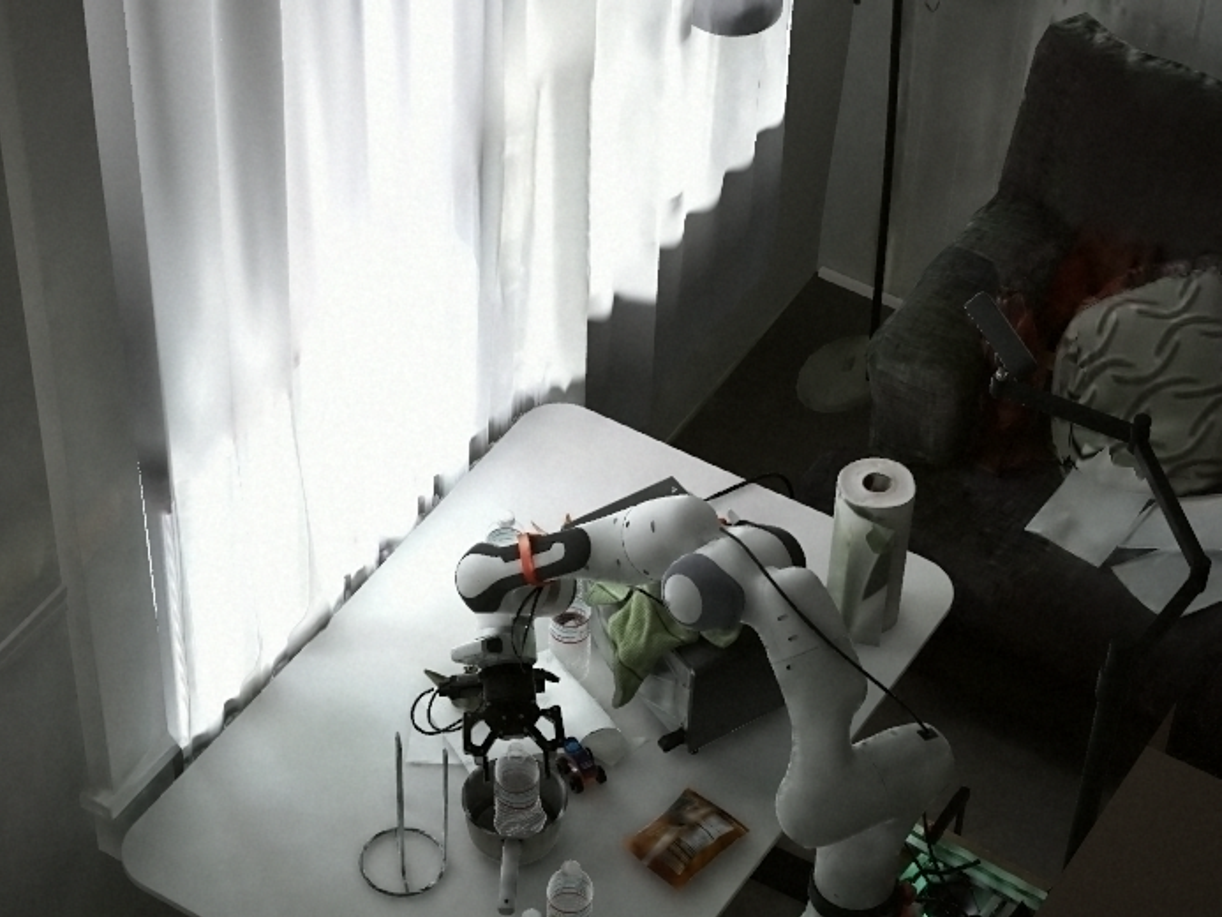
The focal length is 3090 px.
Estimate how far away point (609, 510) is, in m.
4.688
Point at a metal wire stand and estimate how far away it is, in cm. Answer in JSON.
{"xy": [399, 780], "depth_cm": 430.7}
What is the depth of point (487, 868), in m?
4.460
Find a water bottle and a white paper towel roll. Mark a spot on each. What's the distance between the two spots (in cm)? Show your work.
Water bottle: pixel (561, 903), depth: about 422.7 cm
White paper towel roll: pixel (857, 545), depth: about 463.7 cm
Offset across the image: about 65.9 cm
Depth offset = 463.7 - 422.7 = 41.0 cm
Distance = sqrt(offset across the image^2 + depth offset^2) = sqrt(65.9^2 + 41.0^2) = 77.6 cm
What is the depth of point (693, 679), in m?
4.471
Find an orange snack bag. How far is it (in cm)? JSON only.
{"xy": [683, 850], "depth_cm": 444.3}
